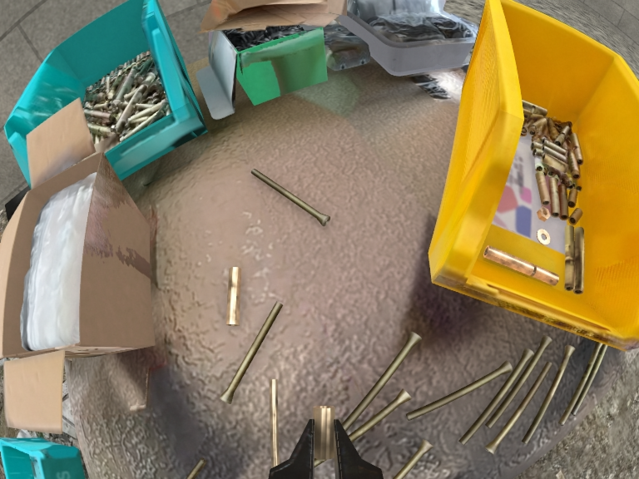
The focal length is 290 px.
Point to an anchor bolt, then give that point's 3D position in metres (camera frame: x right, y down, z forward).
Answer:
(124, 88), at (-0.205, -0.158, 0.231)

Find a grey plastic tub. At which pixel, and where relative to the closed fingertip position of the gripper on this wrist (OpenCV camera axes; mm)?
[388,56], offset (68, -253, 149)

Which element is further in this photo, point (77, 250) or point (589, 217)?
point (589, 217)

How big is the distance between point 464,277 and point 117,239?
0.196 m

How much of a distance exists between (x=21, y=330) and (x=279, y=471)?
0.580 ft

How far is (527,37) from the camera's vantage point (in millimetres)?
167

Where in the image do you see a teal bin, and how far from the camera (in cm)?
[91, 45], 23.7 cm

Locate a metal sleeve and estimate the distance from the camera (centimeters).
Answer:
[555, 195], 17.9 centimeters

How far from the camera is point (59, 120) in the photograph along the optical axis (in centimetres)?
13.8

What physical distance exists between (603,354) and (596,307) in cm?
4.4

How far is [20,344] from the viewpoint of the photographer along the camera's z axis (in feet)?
0.347

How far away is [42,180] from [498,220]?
1.107ft

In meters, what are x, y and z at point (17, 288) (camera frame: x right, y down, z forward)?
(-0.198, 0.032, 0.117)

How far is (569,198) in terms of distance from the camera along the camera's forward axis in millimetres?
179

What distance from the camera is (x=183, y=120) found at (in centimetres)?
19.4

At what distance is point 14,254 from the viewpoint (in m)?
0.120

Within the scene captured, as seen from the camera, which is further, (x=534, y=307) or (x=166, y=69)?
(x=166, y=69)

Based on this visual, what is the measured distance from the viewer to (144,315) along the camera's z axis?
168mm

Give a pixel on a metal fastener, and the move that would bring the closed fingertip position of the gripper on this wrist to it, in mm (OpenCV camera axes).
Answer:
(465, 438), offset (82, 44, 27)

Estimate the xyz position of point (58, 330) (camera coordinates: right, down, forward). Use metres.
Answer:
(-0.137, 0.048, 0.106)

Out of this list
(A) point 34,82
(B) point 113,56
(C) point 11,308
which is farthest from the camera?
(B) point 113,56

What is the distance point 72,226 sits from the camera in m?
0.133
